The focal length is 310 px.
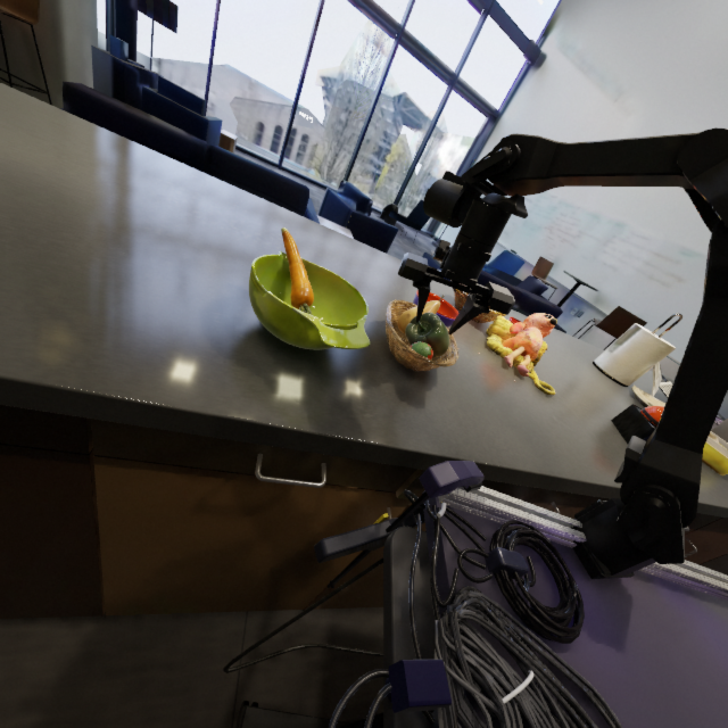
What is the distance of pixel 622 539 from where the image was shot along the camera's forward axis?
340 millimetres

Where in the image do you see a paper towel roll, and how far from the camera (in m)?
(630, 353), 1.202 m

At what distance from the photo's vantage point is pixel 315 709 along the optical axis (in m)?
0.844

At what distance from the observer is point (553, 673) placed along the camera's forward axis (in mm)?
258

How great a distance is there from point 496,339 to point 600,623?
705 mm

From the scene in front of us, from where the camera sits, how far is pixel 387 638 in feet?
0.847

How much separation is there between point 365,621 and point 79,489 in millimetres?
1019

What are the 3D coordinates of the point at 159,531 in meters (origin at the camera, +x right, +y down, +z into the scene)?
(-0.354, 0.291, 0.533)

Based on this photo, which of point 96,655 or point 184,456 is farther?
point 96,655

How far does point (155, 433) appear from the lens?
38.3 cm

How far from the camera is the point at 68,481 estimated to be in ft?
1.375

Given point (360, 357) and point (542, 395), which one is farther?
point (542, 395)

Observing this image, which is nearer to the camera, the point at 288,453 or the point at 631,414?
the point at 288,453

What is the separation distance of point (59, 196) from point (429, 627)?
0.816 m

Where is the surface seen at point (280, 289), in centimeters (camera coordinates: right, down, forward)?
(-14.6, -13.1, 53.9)

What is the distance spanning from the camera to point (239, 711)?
780 millimetres

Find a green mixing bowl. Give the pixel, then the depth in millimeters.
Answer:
(267, 294), 402 millimeters

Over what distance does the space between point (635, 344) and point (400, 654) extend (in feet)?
4.678

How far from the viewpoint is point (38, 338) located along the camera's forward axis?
1.027 feet
